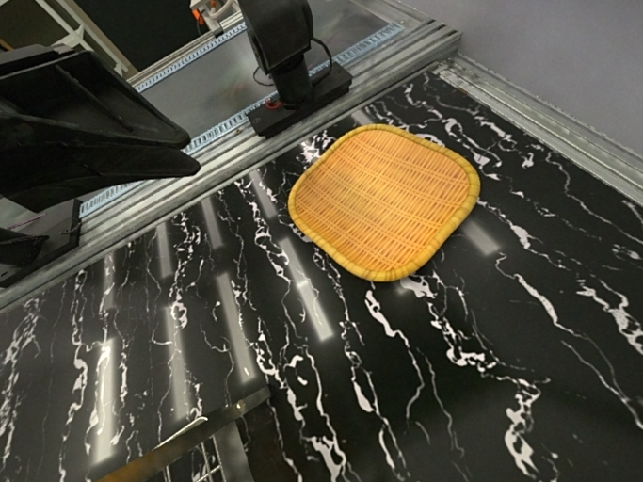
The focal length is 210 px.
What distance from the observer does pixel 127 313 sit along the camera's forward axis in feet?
1.05

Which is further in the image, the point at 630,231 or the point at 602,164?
the point at 602,164

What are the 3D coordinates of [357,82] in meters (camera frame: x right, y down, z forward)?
(0.066, -0.302, 0.409)

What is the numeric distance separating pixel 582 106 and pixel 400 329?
39.7 cm

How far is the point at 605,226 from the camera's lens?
23.2 cm

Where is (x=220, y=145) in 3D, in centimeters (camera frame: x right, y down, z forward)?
(-20.9, -19.5, 42.9)

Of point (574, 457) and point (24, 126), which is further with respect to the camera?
point (574, 457)

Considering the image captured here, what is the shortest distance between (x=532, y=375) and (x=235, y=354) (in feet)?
0.99

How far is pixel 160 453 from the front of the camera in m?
0.11

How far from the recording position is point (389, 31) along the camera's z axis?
447 millimetres

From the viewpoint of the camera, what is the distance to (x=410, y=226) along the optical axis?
0.26m

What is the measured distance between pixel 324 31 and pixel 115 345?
74.6cm

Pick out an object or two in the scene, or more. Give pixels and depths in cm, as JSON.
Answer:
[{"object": "large orange woven plate", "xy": [360, 201], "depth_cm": 29.5}, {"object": "metal dish rack", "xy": [231, 453], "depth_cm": 16.8}]

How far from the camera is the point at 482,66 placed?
392 millimetres

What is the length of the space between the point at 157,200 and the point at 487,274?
0.54 metres

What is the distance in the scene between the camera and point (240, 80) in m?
0.51

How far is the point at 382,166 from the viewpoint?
1.010ft

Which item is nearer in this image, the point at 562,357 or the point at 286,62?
the point at 562,357
